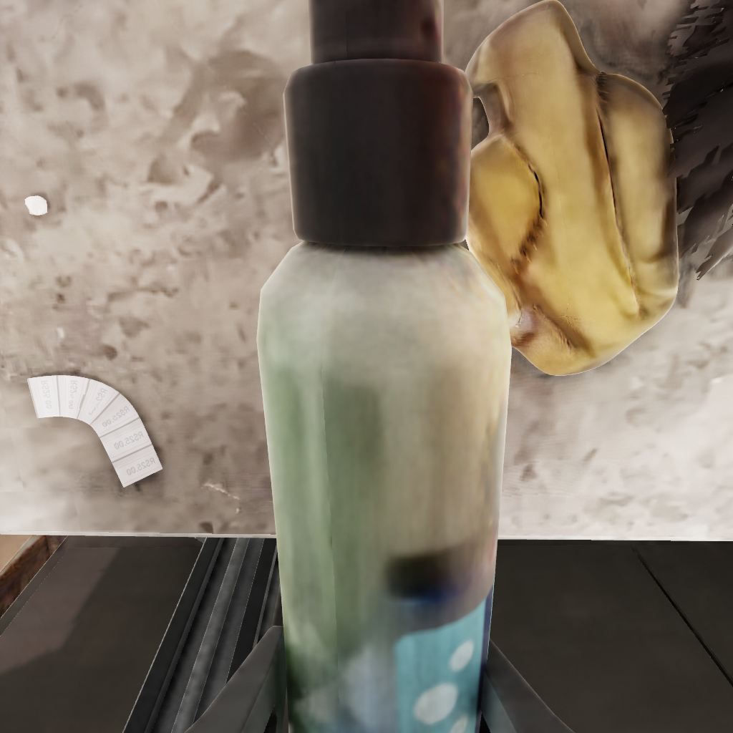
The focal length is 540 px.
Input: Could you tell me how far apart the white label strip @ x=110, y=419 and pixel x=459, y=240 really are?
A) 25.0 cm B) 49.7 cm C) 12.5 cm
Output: A
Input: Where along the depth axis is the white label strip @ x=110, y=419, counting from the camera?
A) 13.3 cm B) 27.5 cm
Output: B
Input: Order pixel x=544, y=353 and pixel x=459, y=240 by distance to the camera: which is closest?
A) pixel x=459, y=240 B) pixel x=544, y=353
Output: A
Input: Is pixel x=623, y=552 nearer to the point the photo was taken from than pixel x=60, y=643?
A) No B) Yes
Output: A
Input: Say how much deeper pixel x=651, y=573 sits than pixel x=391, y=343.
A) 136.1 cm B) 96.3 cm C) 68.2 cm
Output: B
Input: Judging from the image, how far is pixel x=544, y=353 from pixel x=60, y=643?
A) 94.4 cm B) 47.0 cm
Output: A
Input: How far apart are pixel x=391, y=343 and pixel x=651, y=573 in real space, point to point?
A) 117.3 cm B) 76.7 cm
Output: A
